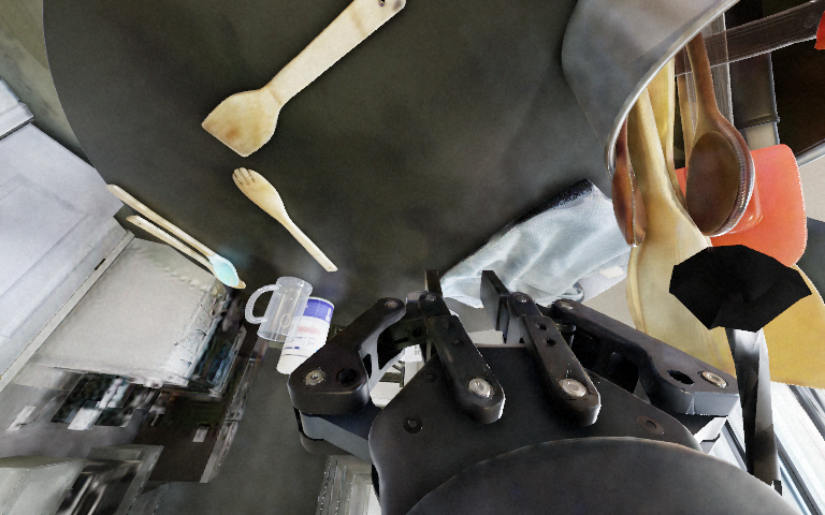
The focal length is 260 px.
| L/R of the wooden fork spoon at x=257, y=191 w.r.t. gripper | left |
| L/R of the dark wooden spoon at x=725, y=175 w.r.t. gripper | right |
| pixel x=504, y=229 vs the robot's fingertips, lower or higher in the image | higher |
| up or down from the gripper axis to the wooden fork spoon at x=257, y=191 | up |
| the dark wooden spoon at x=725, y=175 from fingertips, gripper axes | right: 0.156 m, then up: 0.067 m, then forward: 0.008 m |
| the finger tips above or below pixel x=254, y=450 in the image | above |
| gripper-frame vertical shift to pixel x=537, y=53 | up: 0.178 m |
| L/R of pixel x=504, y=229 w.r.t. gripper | right |
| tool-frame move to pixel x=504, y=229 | right: 0.133 m, then down: 0.037 m, then forward: 0.302 m |
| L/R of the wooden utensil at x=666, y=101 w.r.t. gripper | right |
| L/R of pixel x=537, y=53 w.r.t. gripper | right |
